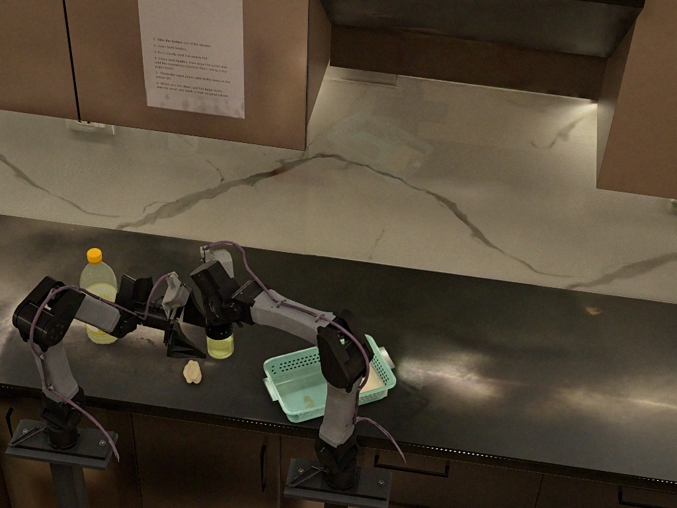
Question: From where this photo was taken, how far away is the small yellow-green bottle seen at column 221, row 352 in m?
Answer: Seen from the camera, the small yellow-green bottle seen at column 221, row 352 lies at a depth of 2.65 m.

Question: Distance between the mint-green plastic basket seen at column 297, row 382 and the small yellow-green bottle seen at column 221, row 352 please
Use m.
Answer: The mint-green plastic basket seen at column 297, row 382 and the small yellow-green bottle seen at column 221, row 352 are 0.21 m apart.

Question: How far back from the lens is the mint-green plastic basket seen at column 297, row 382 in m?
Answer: The z-distance from the camera to the mint-green plastic basket seen at column 297, row 382 is 2.75 m.

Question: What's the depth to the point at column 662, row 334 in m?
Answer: The distance from the camera to the point at column 662, row 334 is 2.92 m.

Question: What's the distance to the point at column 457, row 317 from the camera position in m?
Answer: Looking through the camera, the point at column 457, row 317 is about 2.93 m away.

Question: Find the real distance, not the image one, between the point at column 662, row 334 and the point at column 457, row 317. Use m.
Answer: The Euclidean distance from the point at column 662, row 334 to the point at column 457, row 317 measures 0.51 m.

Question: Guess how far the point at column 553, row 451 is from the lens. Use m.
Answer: Judging by eye, the point at column 553, row 451 is 2.63 m from the camera.

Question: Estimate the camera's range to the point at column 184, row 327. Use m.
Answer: Judging by eye, the point at column 184, row 327 is 2.87 m from the camera.

